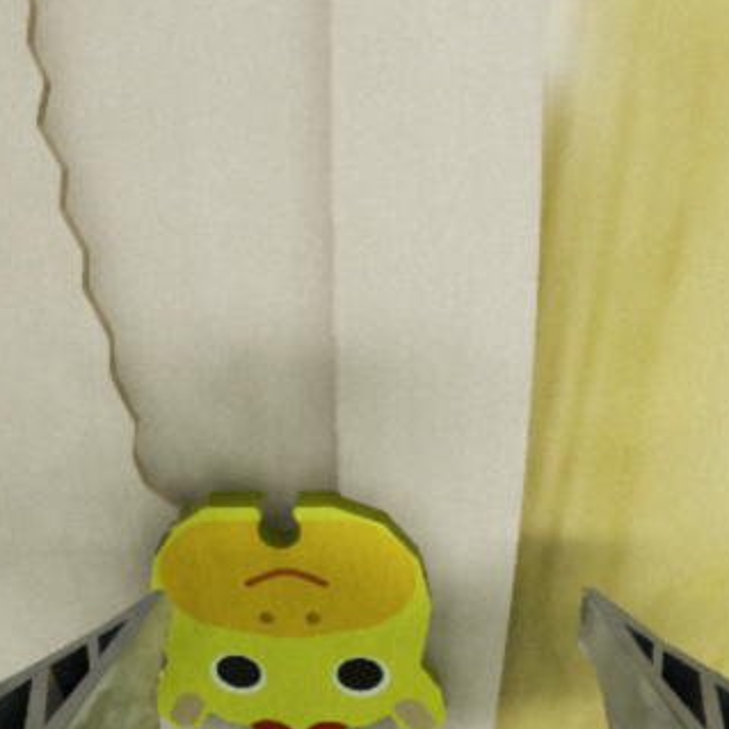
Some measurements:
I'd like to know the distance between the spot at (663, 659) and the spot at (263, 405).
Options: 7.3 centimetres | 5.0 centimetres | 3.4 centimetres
7.3 centimetres
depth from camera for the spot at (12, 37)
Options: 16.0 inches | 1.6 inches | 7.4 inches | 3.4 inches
3.4 inches
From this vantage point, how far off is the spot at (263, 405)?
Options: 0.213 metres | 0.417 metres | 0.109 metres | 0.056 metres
0.109 metres
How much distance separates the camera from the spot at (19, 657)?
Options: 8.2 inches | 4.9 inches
4.9 inches
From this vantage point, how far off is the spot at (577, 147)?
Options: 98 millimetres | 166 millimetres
98 millimetres
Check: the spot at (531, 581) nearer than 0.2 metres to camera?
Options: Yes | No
Yes
